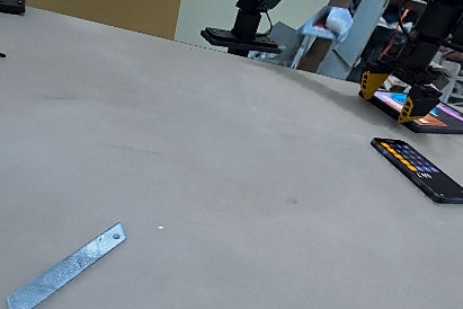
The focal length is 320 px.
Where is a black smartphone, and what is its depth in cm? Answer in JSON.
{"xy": [424, 177], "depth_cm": 46.8}
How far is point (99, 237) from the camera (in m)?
0.264
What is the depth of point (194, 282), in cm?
25.5
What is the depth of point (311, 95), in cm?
66.7
